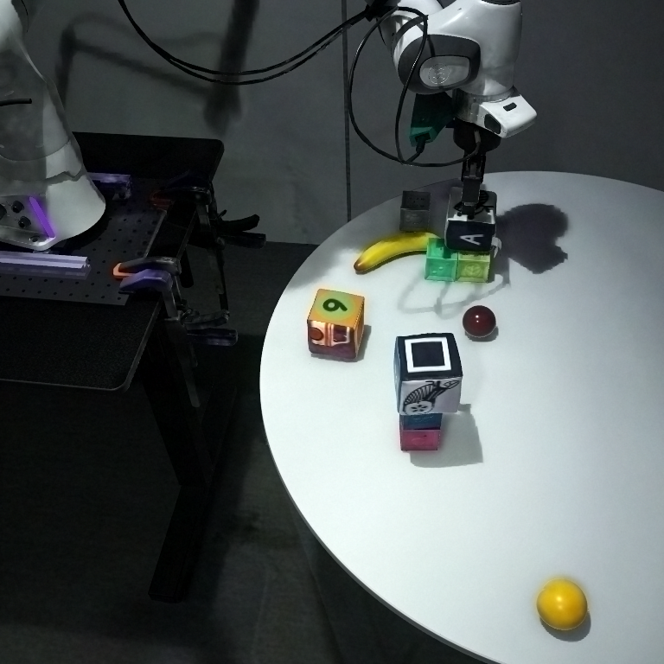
* **distance from camera to the dark red plum seen at 483,323 (m):** 1.21
* **the yellow banana seen at 368,258 depth value (m):** 1.34
* **spatial distance the toy cube block seen at 330,312 to the light green building block seen at 475,270 (m):** 0.29
* **Euclidean distance the dark red plum seen at 483,323 to the yellow banana seen at 368,258 (m):** 0.25
* **greater camera distance (the spot at pixel 26,414, the spot at pixel 68,312):** spot at pixel 26,414
* **farther target (the spot at pixel 213,298, the spot at pixel 535,351):** spot at pixel 213,298
